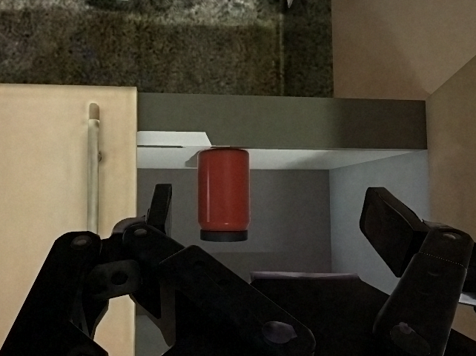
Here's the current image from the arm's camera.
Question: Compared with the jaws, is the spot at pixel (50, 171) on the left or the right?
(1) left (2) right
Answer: (1)

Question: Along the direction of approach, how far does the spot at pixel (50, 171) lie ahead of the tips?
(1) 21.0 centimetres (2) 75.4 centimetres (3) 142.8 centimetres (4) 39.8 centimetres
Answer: (1)

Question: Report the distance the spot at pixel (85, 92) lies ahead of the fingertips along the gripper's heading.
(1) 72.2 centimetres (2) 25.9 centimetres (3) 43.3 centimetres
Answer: (2)

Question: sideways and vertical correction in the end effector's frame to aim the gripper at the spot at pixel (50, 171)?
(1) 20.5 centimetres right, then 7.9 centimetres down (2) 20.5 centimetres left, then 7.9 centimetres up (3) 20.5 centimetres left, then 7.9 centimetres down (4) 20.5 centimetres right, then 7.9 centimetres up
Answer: (3)

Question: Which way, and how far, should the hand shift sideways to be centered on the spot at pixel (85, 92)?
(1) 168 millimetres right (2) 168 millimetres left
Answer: (2)

